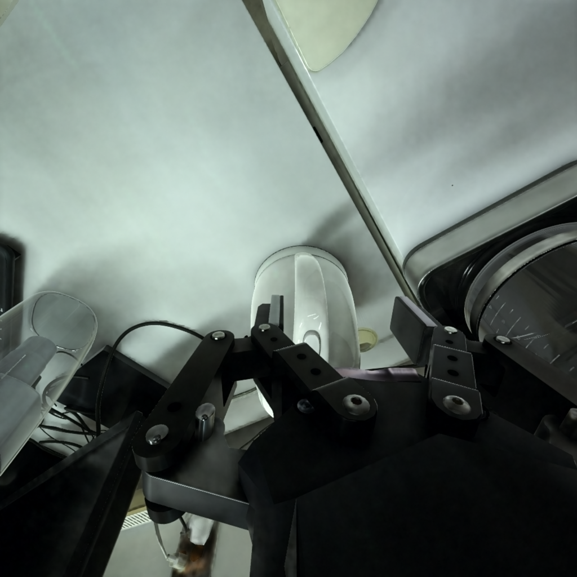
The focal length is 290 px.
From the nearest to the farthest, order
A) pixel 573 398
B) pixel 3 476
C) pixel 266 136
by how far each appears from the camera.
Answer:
1. pixel 573 398
2. pixel 266 136
3. pixel 3 476

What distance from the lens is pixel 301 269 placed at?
0.316 meters

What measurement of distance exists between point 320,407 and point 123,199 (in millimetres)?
454

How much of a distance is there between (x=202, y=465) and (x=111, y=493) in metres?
0.363

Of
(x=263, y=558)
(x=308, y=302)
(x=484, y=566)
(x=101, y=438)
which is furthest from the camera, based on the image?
(x=101, y=438)

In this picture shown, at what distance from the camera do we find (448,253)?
0.922ft

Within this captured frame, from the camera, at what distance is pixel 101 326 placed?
22.09 inches

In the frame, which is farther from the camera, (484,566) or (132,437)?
(132,437)

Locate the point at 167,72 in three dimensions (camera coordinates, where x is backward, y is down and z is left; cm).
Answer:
(-33.9, -25.1, 14.1)

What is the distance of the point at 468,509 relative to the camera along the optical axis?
0.113 ft

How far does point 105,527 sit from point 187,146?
615 mm

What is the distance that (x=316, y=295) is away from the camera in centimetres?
28.2

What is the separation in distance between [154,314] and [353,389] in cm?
53.7

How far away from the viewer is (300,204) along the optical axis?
0.427 meters

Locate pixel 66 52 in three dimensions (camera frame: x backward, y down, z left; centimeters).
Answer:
(-32.9, -26.5, 25.0)

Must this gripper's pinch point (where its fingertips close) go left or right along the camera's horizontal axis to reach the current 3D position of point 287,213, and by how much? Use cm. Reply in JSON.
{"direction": "left", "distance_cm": 3.1}

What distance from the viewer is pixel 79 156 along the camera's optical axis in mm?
390

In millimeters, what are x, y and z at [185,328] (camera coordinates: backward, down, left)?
(-558, 77, 196)

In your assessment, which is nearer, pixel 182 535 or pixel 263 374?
pixel 263 374

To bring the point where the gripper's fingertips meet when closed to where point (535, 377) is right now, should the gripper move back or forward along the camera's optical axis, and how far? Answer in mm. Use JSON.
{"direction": "back", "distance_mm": 76}

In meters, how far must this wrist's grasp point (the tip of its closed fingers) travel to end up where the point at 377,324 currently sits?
0.413

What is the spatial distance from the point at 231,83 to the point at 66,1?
0.586 ft

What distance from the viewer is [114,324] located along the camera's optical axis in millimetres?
558

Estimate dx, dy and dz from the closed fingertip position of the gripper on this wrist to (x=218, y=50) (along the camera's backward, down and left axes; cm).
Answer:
(-15.3, -27.8, 10.8)

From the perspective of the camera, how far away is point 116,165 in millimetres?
397

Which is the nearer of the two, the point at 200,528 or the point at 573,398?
the point at 573,398

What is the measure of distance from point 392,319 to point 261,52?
33.8cm
